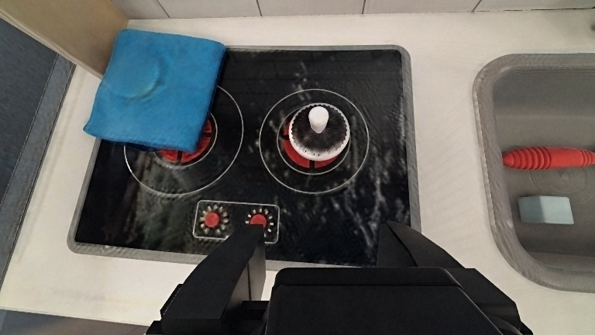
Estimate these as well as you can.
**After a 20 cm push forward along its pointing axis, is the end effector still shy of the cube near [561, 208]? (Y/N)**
N

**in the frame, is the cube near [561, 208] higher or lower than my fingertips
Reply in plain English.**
The cube near [561, 208] is higher in the frame.

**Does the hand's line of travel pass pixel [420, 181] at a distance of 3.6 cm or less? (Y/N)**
N

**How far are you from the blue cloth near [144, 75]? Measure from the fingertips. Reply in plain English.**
From the end effector fingertips to the blue cloth near [144, 75] it is 21.4 cm.

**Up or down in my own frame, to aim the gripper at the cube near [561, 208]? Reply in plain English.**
In the end effector's frame, pointing straight at the cube near [561, 208] requires the gripper to move down.

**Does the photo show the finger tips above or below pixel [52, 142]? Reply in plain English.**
In the photo, the finger tips are below pixel [52, 142].

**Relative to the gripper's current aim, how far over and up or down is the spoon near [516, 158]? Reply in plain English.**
The lateral and vertical move bringing the gripper in line with the spoon near [516, 158] is 21.1 cm to the right and 1.4 cm up.

